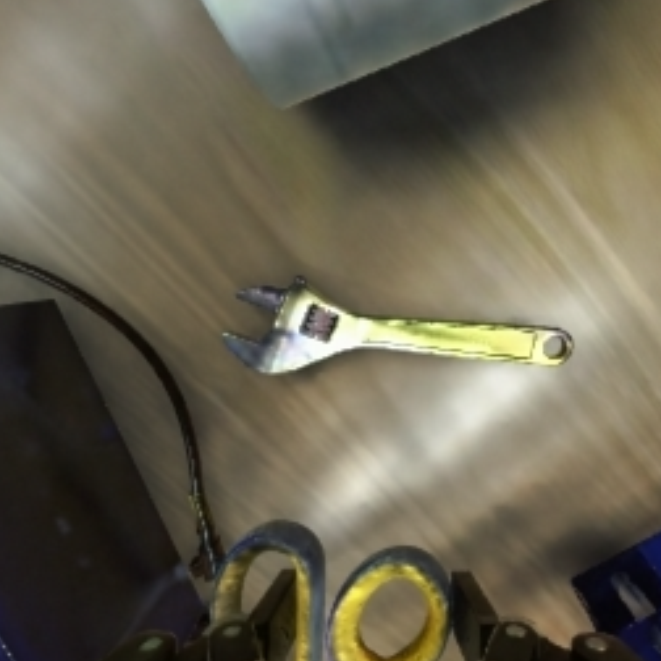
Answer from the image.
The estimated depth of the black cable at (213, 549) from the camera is 20 cm.
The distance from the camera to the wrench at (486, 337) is 17 cm.
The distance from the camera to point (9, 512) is 15 cm.
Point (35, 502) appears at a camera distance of 16 cm.
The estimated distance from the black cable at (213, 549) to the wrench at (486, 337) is 17 cm.
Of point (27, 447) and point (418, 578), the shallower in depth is point (418, 578).
